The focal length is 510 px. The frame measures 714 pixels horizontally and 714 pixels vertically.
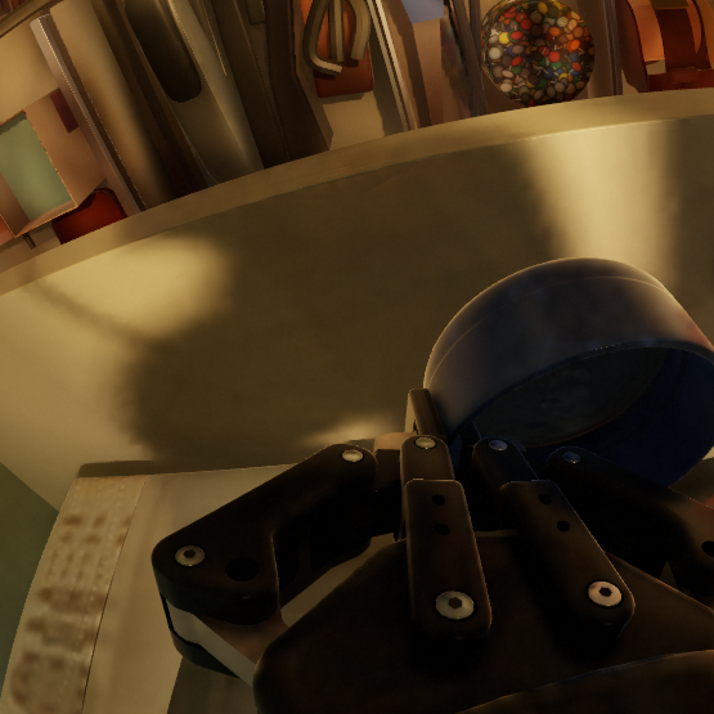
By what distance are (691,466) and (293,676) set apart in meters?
0.166

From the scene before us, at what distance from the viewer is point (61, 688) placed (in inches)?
8.22

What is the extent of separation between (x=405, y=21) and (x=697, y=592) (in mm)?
377

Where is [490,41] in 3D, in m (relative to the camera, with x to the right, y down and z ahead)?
(0.088, -0.211, 0.288)

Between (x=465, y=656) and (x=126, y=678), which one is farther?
(x=126, y=678)

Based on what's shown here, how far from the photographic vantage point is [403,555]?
88 mm

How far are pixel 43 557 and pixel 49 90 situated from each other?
34.0cm

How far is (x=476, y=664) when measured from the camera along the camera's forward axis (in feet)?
0.211

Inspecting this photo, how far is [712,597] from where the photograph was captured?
7.9 centimetres

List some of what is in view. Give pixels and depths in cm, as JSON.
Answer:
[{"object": "little scissors", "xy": [474, 62], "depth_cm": 30.8}, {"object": "round multicoloured container", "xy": [542, 59], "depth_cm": 29.3}]

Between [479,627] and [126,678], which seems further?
[126,678]

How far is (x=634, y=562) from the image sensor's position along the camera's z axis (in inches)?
4.20

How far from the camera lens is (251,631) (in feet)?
0.249

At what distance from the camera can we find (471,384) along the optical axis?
0.445ft

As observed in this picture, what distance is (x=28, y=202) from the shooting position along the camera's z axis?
33.0cm

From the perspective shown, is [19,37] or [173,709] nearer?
[173,709]

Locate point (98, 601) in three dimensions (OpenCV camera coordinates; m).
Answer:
(-0.152, 0.143, 0.248)

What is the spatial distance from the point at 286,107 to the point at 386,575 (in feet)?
1.056
